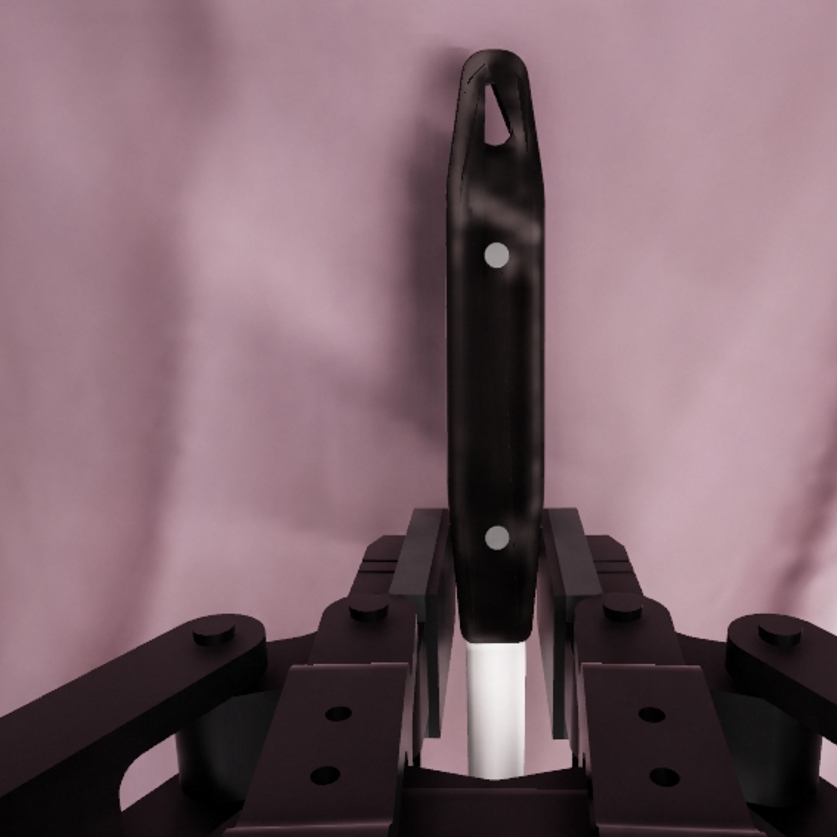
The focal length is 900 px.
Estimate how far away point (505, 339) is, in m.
0.144
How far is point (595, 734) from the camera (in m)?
0.080
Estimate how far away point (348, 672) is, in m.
0.091
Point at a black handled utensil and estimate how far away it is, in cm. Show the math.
Location: (487, 487)
Opposite edges: (446, 414), (545, 414)
Size in the image = 545 − 446 = 99 px
True size ≈ 1.6 cm
Depth = focal length × true size / size in the image = 900 × 1.6 / 99 = 14.5 cm
